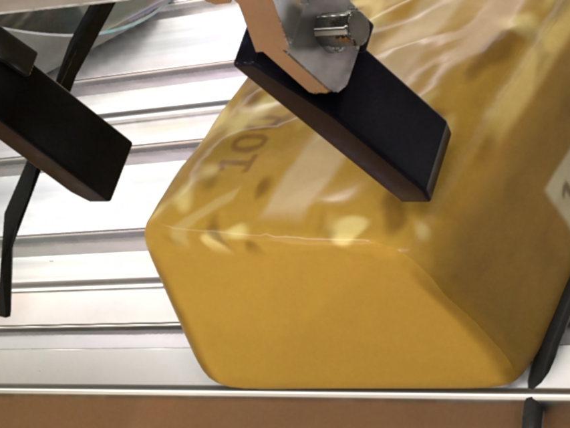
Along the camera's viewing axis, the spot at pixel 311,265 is 40 cm out.
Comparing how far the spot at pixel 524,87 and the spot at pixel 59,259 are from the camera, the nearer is the spot at pixel 524,87.
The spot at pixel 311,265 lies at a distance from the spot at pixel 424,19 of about 7 cm.
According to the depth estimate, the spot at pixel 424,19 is 44 cm from the camera.
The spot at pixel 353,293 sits 40 cm from the camera.
